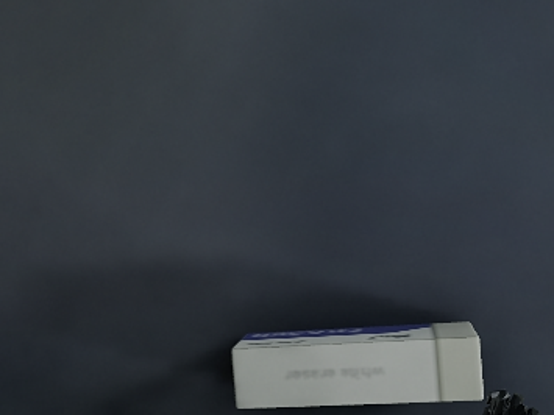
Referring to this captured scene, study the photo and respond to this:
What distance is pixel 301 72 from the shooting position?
0.173m

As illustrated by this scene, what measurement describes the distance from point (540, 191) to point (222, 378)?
0.224ft

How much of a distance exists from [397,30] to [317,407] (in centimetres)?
7.2

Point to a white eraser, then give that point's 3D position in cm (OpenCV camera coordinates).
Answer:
(419,351), at (2.3, 2.4, 15.4)

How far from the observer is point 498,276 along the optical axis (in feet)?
0.554

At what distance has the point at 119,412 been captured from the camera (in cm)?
17.9

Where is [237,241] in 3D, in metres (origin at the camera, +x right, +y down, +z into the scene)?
(-0.008, 0.006, 0.175)

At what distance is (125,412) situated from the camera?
0.178 metres

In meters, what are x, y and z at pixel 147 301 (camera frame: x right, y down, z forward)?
(-0.025, 0.019, 0.177)

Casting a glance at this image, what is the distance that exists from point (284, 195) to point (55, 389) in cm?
6.1

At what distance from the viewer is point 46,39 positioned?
7.04 inches

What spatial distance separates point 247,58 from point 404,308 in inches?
2.18

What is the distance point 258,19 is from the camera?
0.173m

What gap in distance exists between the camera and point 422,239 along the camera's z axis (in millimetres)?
170

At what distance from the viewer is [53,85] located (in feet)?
0.586
